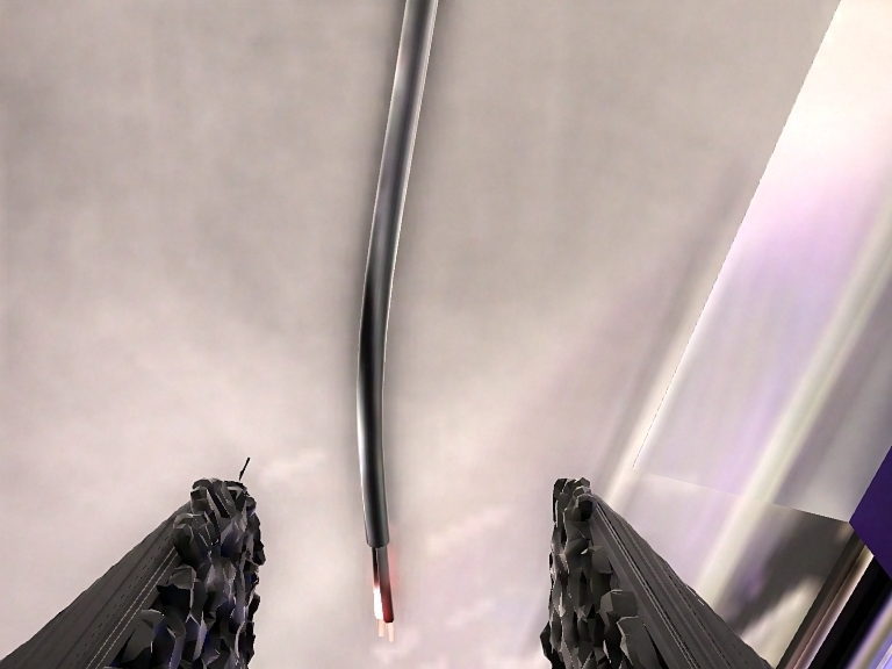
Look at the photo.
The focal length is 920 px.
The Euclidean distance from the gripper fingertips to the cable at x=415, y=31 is 5.3 cm.
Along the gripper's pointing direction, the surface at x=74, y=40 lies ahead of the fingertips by 3.1 cm.
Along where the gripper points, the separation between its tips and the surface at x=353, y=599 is 2.1 cm.
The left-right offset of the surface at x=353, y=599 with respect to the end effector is 0.8 cm left.
